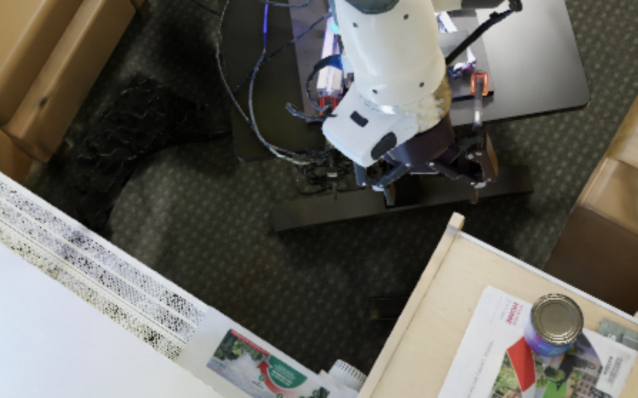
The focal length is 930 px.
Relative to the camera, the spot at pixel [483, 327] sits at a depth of 1.49m.
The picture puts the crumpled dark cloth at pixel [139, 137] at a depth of 2.41m.
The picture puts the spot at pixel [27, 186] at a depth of 2.42m.
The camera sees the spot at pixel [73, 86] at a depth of 2.26m.
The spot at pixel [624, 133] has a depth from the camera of 1.83m.
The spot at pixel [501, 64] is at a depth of 1.58m.
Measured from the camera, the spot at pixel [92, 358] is 1.46m away.
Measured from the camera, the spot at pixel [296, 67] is 1.62m away.
